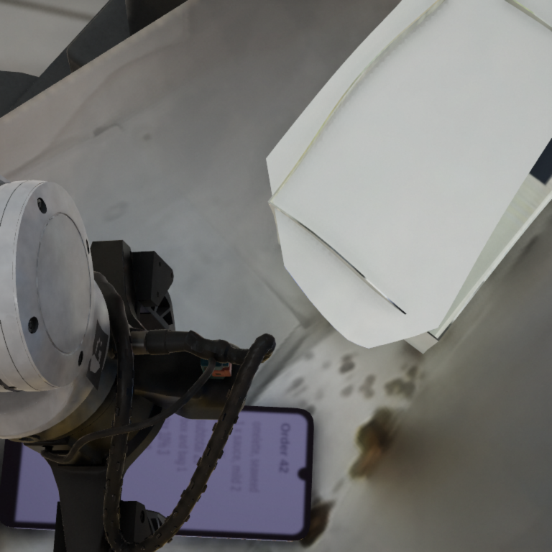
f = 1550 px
the point at (367, 328) range from camera = 81.5 cm
range to the point at (506, 326) = 88.3 cm
the point at (33, 440) compared to the point at (397, 3), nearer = The point at (33, 440)
measured depth of the point at (259, 489) = 84.5 cm
the point at (531, 468) range from camera = 85.8 cm
depth reading for the point at (387, 151) = 84.5 cm
